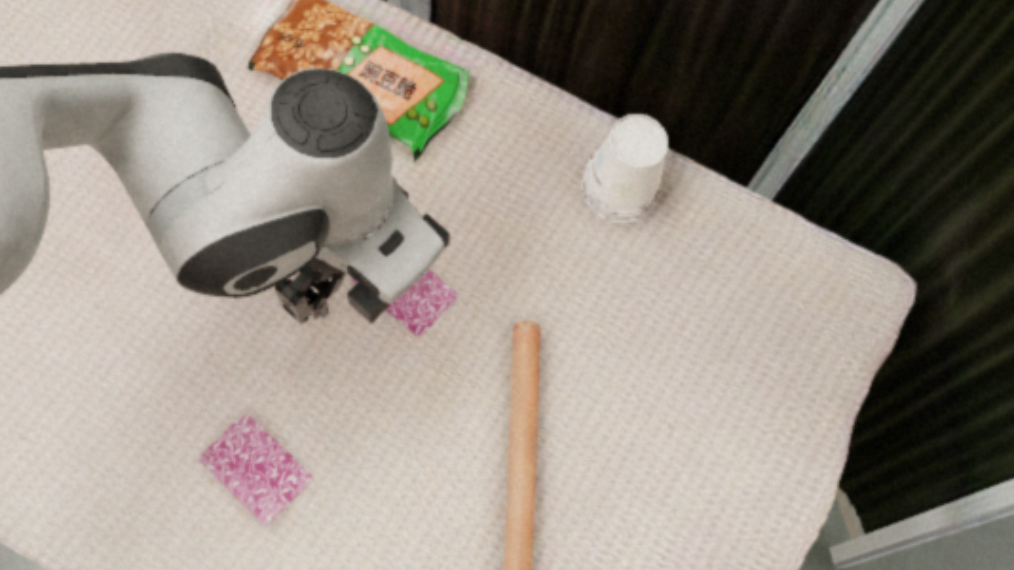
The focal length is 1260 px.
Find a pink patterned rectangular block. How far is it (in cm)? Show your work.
Pixel: (261, 477)
Opposite edges: (222, 435), (290, 503)
Apparent span = √((290 − 222)² + (503 − 435)²) = 96 px
True span ≈ 8.5 cm
Depth = focal length × true span / apparent span = 1260 × 8.5 / 96 = 111.6 cm
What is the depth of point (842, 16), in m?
1.340
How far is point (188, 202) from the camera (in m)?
0.832
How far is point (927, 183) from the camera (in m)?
1.206
